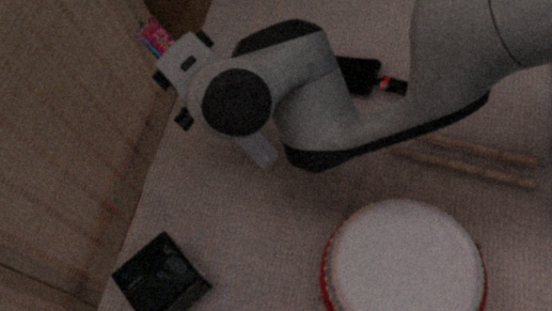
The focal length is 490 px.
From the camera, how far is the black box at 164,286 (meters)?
0.764
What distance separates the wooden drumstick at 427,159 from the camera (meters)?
0.867
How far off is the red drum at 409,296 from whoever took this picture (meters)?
0.655
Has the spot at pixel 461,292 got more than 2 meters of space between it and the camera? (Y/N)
N
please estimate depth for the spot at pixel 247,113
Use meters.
0.497
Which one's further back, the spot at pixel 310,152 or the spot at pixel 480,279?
spot at pixel 480,279
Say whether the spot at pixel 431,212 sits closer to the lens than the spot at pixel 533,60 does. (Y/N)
N
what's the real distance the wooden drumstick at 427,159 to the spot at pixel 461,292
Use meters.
0.280
